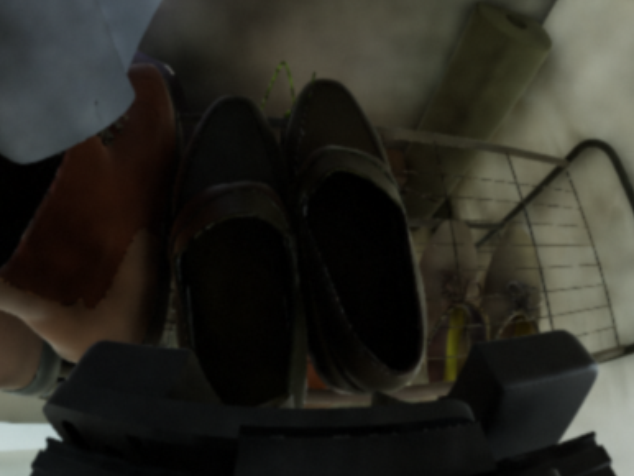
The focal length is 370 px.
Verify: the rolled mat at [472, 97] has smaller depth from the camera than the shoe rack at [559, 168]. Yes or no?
no
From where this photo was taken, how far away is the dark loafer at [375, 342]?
26.4 centimeters
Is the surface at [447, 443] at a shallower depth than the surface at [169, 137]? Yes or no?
yes
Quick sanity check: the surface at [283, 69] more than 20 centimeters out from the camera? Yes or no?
yes
